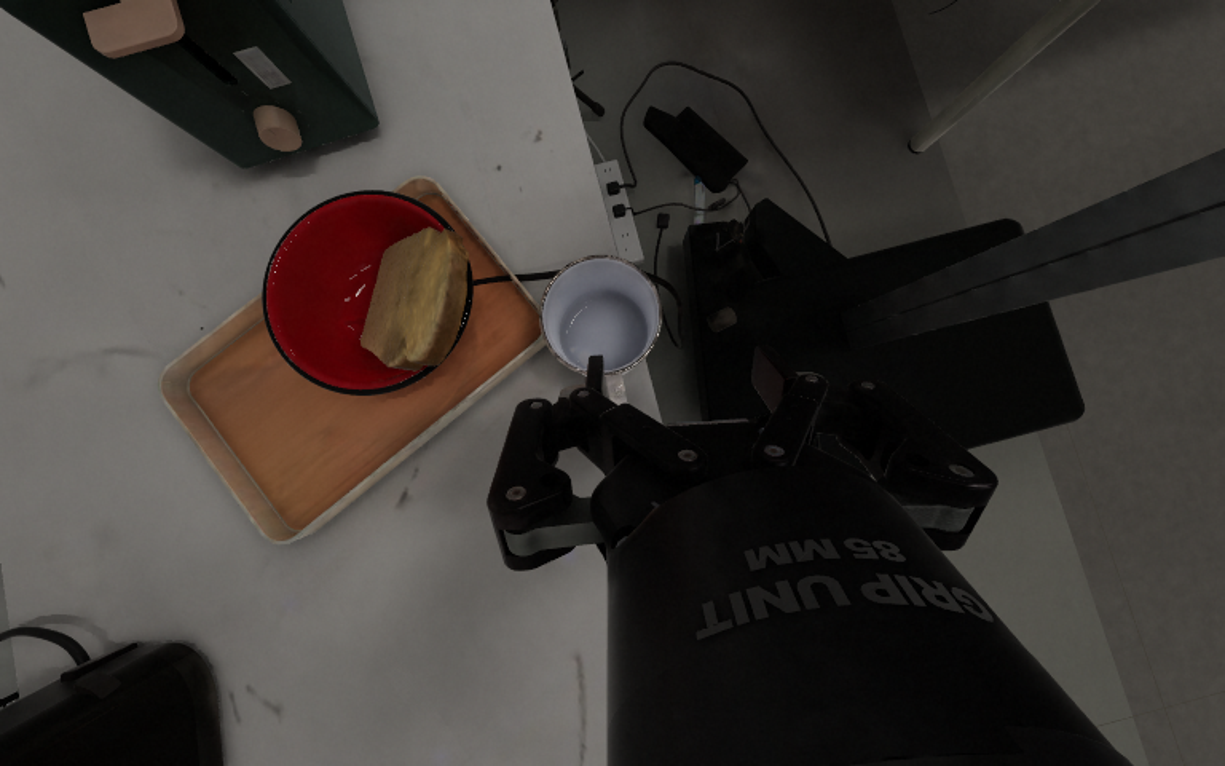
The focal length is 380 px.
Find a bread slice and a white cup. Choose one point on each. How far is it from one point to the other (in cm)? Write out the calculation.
Bread slice: pixel (401, 310), depth ≈ 27.9 cm
White cup: pixel (586, 326), depth ≈ 34.8 cm
Gap across the image ≈ 13.1 cm
Depth gap = 34.8 - 27.9 = 6.9 cm
Total distance = sqrt(gap across the image^2 + depth gap^2) = sqrt(13.1^2 + 6.9^2) = 14.8 cm
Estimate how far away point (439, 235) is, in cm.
26.7
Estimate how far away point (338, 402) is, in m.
0.34
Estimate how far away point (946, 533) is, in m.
0.11
